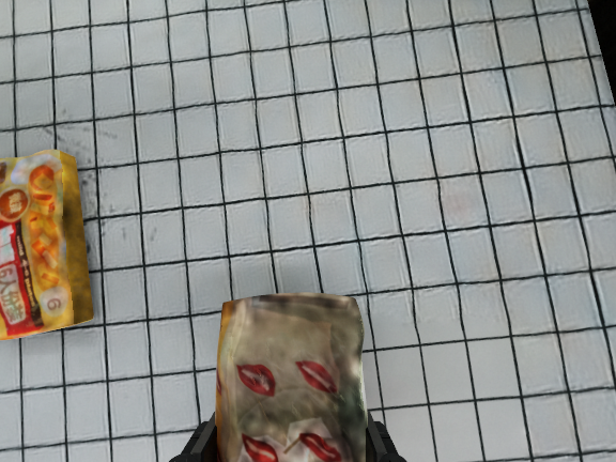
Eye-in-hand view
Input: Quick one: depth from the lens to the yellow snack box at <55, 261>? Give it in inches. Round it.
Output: 8 inches
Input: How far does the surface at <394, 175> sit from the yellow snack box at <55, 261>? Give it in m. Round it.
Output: 0.29 meters
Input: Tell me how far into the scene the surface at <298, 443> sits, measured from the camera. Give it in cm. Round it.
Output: 14 centimeters
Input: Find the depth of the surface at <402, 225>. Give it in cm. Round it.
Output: 23 centimeters
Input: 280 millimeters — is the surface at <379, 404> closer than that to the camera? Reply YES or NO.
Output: YES
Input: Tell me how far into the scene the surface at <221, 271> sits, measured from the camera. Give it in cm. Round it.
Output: 23 centimeters
